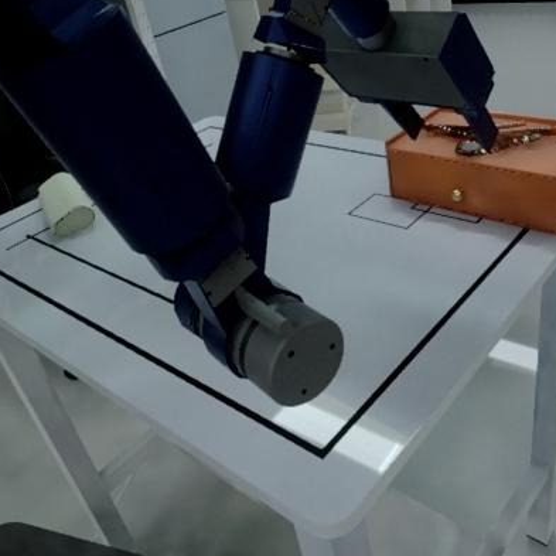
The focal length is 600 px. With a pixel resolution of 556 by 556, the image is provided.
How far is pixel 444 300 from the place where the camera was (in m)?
0.615

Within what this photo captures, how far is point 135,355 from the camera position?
2.116ft

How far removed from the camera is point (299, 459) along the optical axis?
1.602 feet

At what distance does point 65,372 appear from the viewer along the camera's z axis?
187.6cm

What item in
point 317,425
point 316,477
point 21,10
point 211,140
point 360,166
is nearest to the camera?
point 21,10

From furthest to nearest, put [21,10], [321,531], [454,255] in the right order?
[454,255] → [321,531] → [21,10]

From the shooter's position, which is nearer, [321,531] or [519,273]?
[321,531]

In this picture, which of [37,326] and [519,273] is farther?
[37,326]

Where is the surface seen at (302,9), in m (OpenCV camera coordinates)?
(0.017, -0.180, 0.397)

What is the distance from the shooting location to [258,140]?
0.400 m

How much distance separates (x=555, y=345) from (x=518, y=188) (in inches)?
12.98

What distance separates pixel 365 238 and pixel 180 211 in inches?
18.16

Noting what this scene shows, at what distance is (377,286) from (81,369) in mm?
322

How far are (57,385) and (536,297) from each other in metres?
1.479

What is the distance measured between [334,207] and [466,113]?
0.310 metres

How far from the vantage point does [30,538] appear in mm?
1008

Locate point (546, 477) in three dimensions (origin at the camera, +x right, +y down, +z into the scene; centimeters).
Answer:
(48.3, 35.8, 104.0)

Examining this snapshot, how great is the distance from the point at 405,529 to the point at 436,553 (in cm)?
6.3

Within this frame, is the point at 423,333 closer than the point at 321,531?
No

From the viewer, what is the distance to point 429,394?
51.4 centimetres

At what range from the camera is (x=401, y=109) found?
0.642m

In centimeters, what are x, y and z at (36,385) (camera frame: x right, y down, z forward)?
(-39.9, 17.8, 105.5)

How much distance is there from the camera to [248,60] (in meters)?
0.398
